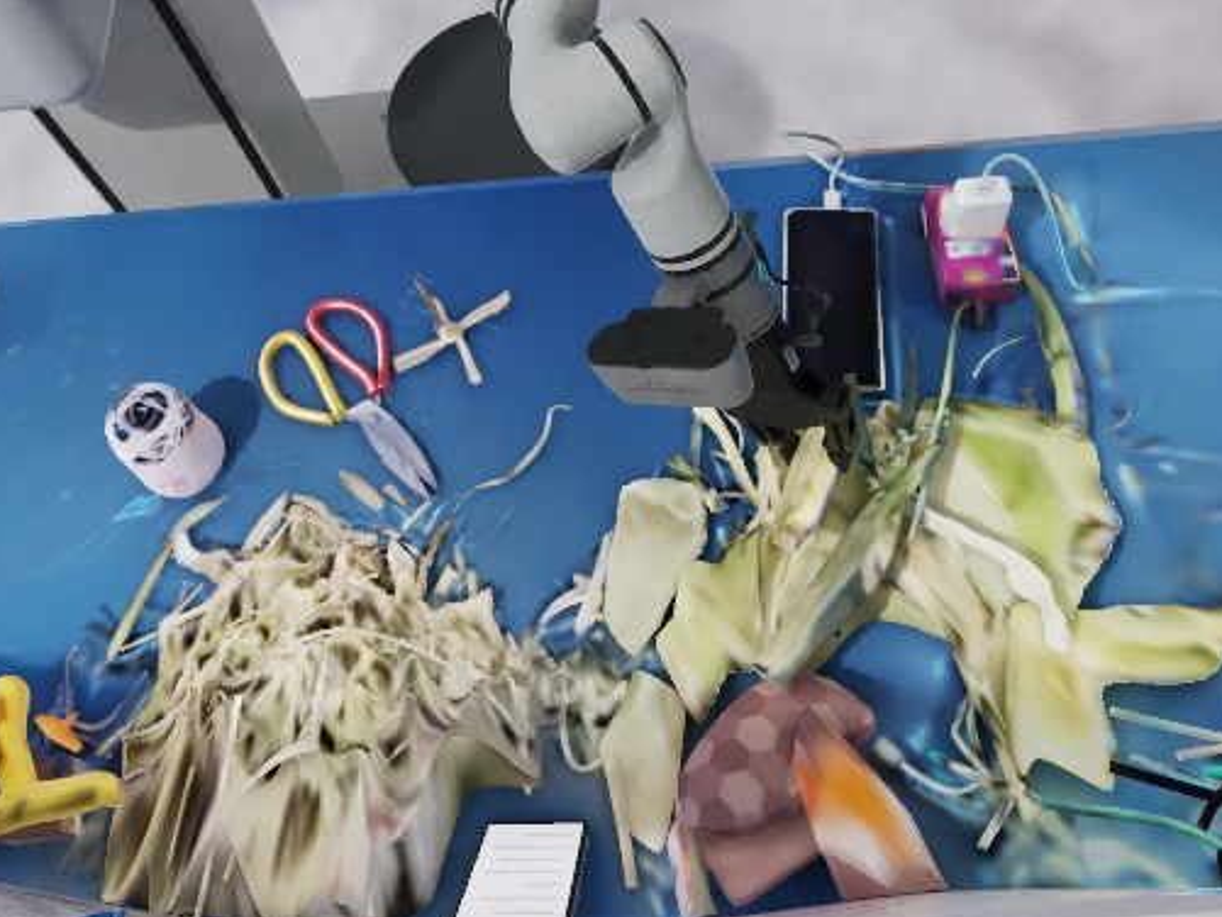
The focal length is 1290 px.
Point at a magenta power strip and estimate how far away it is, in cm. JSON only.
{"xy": [962, 276], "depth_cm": 102.9}
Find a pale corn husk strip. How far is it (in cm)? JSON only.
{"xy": [1023, 581], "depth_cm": 89.7}
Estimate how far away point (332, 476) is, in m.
1.070
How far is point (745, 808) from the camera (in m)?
0.826
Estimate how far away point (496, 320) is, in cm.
111.5
